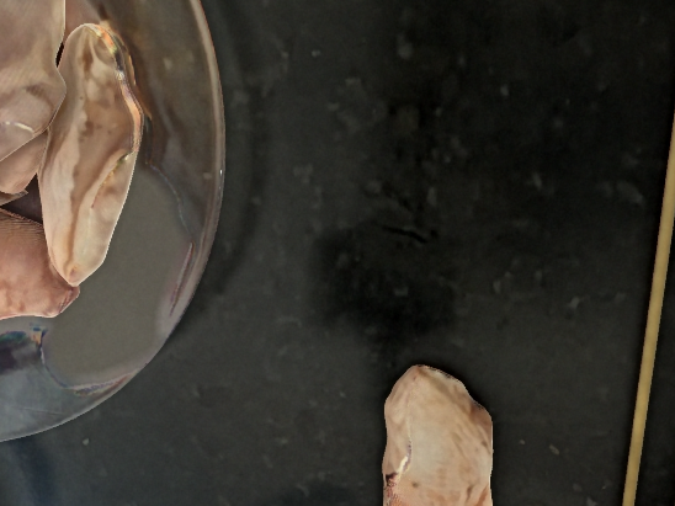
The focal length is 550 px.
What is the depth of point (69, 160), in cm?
17.3
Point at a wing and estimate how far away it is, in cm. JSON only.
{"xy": [457, 454], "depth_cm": 20.6}
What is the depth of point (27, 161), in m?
0.18
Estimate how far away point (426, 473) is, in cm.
20.9
